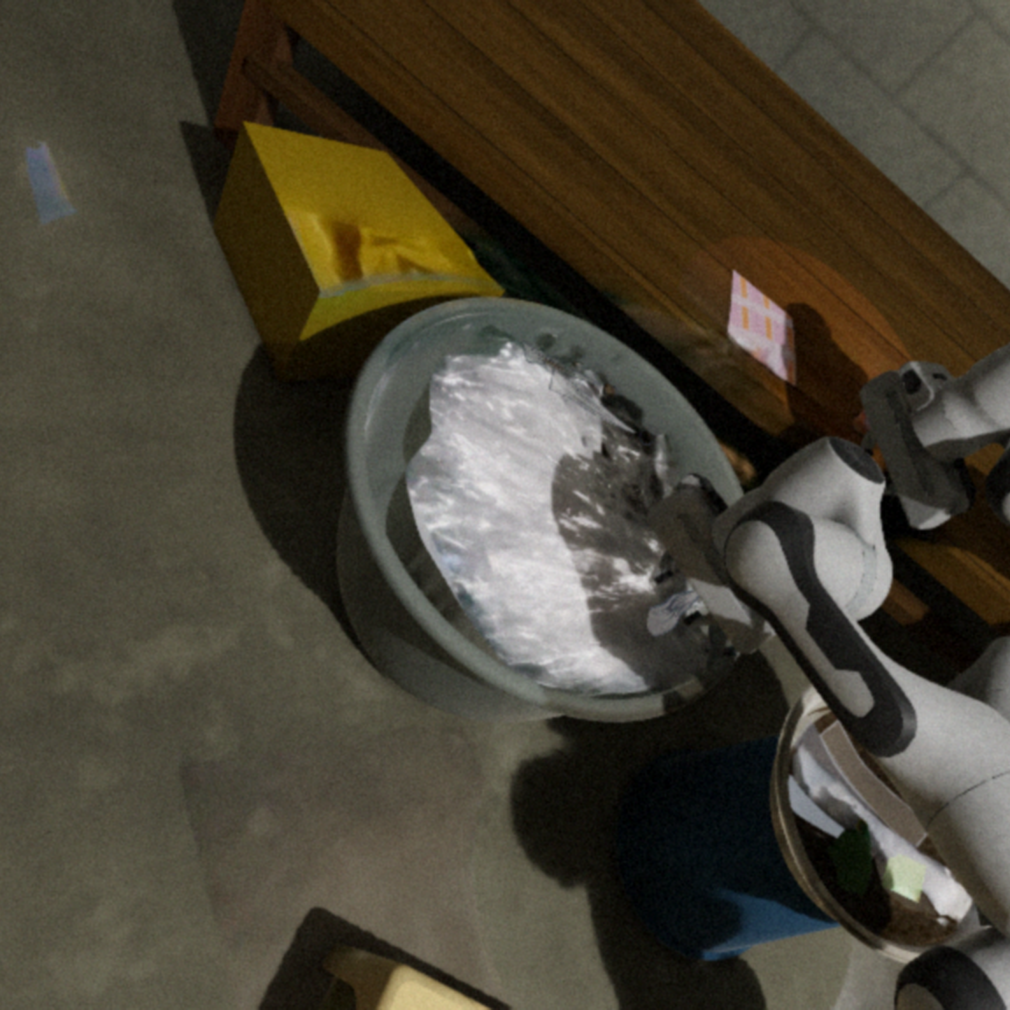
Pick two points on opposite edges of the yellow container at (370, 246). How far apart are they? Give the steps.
Physical span ≈ 29.6 cm
Opposite edges: (237, 283), (413, 185)
Apparent span = √((413 − 237)² + (283 − 185)²) = 201 px
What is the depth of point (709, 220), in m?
1.453
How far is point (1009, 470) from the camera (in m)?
0.999
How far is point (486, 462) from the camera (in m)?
1.153
